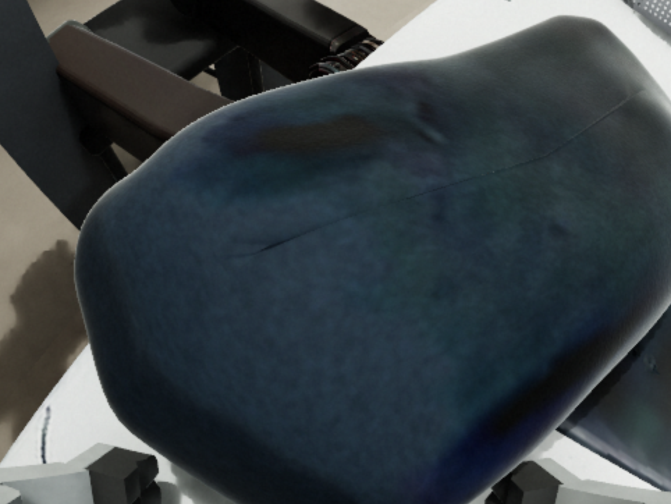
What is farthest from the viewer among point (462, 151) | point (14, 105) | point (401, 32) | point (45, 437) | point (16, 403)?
point (16, 403)

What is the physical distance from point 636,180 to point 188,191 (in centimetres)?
9.1

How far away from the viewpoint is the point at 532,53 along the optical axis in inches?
3.81

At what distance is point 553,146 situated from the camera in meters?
0.076

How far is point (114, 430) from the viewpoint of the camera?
3.75 inches

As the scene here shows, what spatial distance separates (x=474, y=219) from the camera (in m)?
0.061

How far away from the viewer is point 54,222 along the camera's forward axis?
3.188ft

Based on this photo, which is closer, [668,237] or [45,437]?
[668,237]

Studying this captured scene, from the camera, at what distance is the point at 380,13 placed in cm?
143.4

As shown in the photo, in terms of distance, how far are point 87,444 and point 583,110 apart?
164 millimetres

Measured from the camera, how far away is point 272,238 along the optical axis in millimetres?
53

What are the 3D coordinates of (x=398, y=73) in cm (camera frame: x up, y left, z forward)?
(4.1, -1.5, 8.4)

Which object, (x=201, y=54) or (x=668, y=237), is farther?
(x=201, y=54)

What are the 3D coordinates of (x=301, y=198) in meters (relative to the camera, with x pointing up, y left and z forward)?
(0.008, 0.005, 0.057)

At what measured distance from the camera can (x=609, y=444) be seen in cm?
9.6

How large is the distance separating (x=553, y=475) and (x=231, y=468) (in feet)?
0.217

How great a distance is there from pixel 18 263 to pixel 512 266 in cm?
127.1
